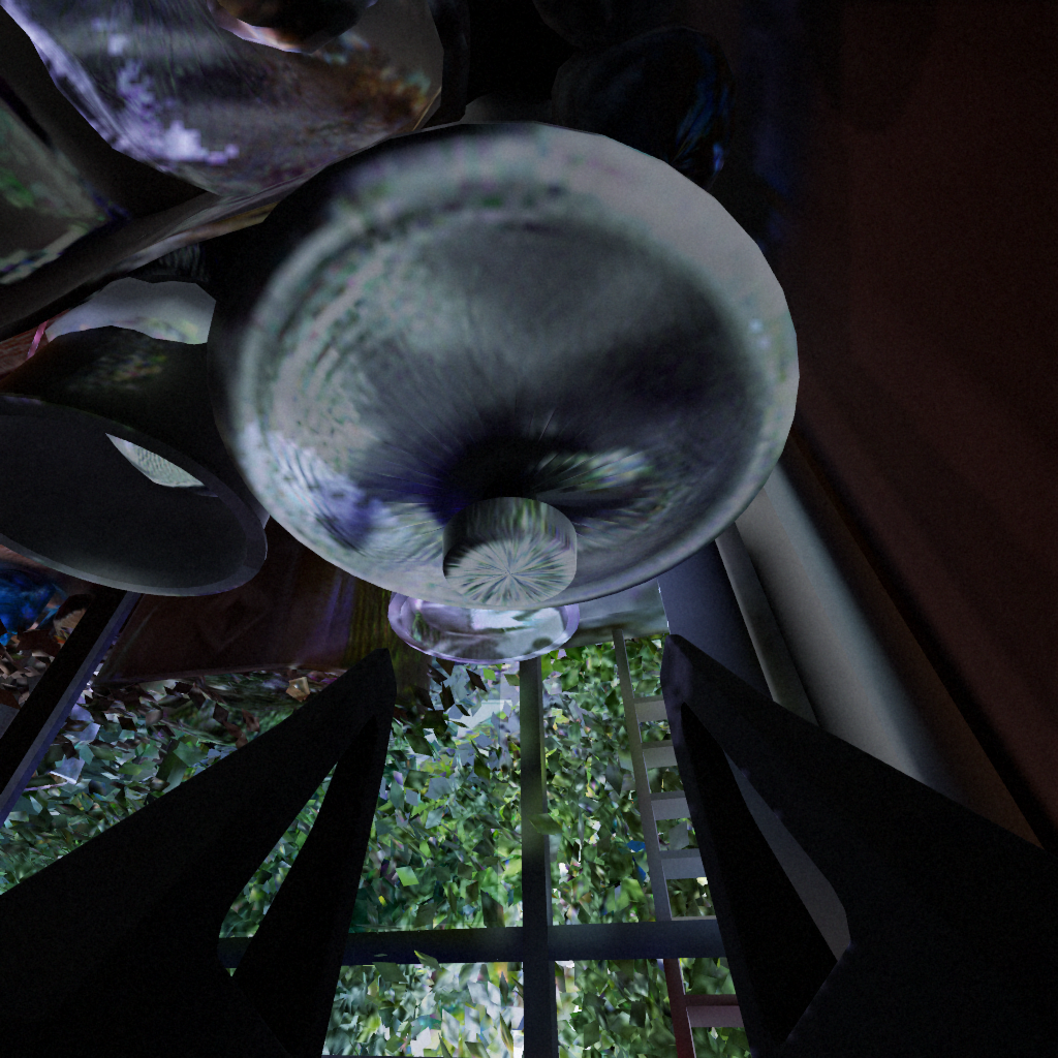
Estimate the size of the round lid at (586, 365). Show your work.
Physical span ≈ 16.6 cm
Opposite edges: (206, 365), (798, 365)
Apparent span = 798 - 206 = 592 px
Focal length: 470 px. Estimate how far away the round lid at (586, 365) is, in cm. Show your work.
Distance = focal length * physical span / apparent span = 470 * 16.6 / 592 = 13.2 cm
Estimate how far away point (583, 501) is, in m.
0.157
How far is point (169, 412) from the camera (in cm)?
28.3
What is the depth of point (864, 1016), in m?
0.049
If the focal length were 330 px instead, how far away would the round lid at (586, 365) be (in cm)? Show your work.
Distance = focal length * physical span / apparent span = 330 * 16.6 / 592 = 9.3 cm
